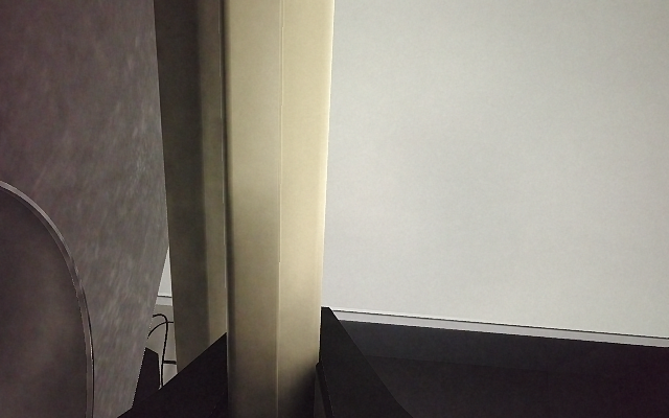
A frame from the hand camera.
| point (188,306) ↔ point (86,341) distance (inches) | 3.3 |
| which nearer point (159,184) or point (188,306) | point (188,306) |
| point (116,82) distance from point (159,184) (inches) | 5.9 |
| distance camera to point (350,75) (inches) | 31.3 |
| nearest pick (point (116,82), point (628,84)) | point (116,82) |
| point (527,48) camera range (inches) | 28.5 |
